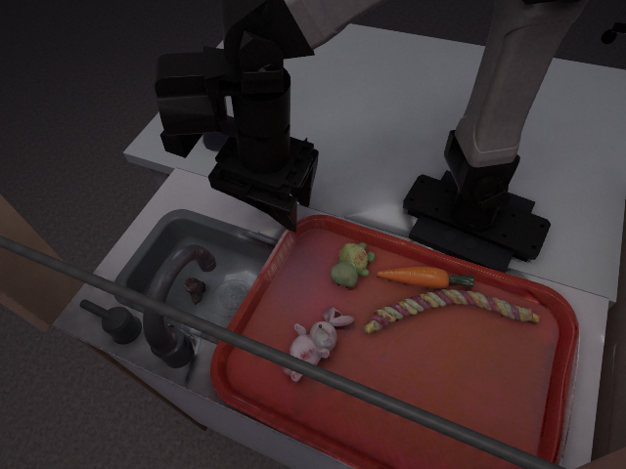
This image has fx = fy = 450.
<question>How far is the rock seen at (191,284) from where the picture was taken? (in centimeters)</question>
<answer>69.2</answer>
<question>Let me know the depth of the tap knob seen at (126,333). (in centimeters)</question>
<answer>59.8</answer>
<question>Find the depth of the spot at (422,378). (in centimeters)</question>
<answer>55.1</answer>
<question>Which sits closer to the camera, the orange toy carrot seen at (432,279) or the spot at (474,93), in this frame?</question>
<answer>spot at (474,93)</answer>
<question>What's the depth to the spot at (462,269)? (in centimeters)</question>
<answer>62.0</answer>
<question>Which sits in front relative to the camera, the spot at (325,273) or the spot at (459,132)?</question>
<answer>spot at (459,132)</answer>
